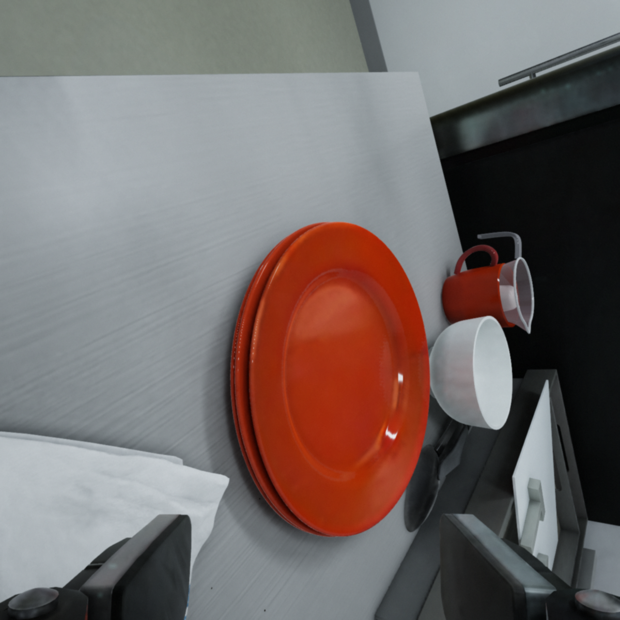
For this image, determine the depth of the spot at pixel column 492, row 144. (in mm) I'd say 663 millimetres.
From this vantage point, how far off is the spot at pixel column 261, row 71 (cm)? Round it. The depth is 175 centimetres.
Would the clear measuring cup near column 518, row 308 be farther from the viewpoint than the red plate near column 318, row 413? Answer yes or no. Yes.
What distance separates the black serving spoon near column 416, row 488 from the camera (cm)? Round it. I'd say 49 centimetres.
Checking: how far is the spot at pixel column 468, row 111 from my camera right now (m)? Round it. It's roughly 0.66 metres from the lens.
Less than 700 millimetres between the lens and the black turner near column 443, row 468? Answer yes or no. Yes.
